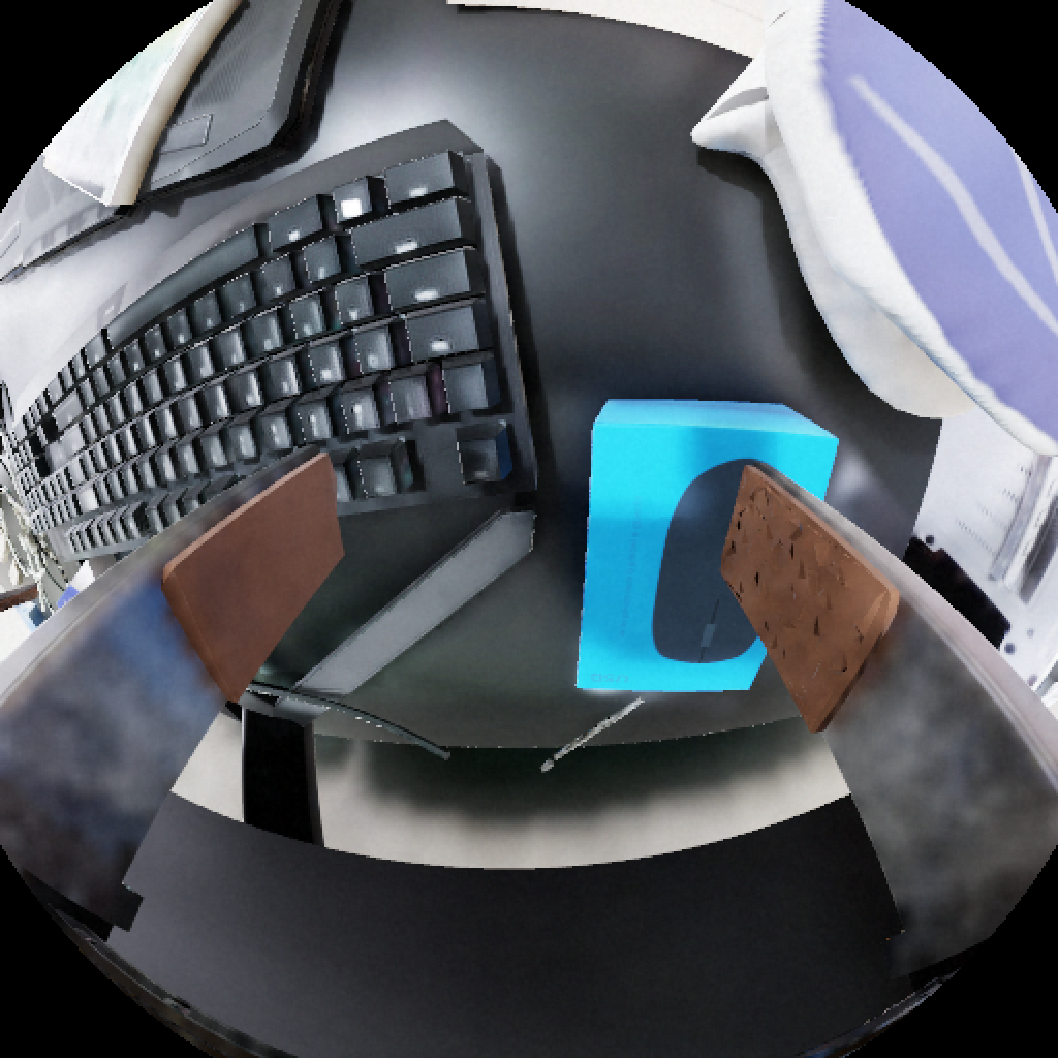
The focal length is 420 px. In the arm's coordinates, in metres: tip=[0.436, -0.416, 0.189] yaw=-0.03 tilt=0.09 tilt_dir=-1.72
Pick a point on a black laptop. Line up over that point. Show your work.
Black laptop: pixel (232, 149)
Where the gripper would land: (542, 398)
Error right in the picture ≈ -0.128 m
Error up in the picture ≈ 0.121 m
Picture right, in the arm's axes = (cos(yaw), sin(yaw)) = (cos(-0.03), sin(-0.03)) = (1.000, -0.030)
Picture up, in the arm's axes = (-sin(yaw), cos(yaw)) = (0.030, 1.000)
Move = error right × picture right + error up × picture up = -0.128 × (1.000, -0.030) + 0.121 × (0.030, 1.000) = (-0.124, 0.125) m
Goal = tip + move = (0.436, -0.416) + (-0.124, 0.125) = (0.312, -0.291) m
Distance to move = √((-0.124)² + 0.125²) = 0.176 m
Lined up before the move (within 0.02 m)? 0.176 ≥ 0.02, so no
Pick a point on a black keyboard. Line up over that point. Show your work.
Black keyboard: pixel (399, 379)
Where the gripper would land: (542, 398)
Error right in the picture ≈ -0.046 m
Error up in the picture ≈ 0.016 m
Picture right, in the arm's axes = (cos(yaw), sin(yaw)) = (cos(-0.03), sin(-0.03)) = (1.000, -0.030)
Picture up, in the arm's axes = (-sin(yaw), cos(yaw)) = (0.030, 1.000)
Move = error right × picture right + error up × picture up = -0.046 × (1.000, -0.030) + 0.016 × (0.030, 1.000) = (-0.046, 0.017) m
Goal = tip + move = (0.436, -0.416) + (-0.046, 0.017) = (0.390, -0.399) m
Distance to move = √((-0.046)² + 0.017²) = 0.049 m
Lined up before the move (within 0.02 m)? 0.049 ≥ 0.02, so no
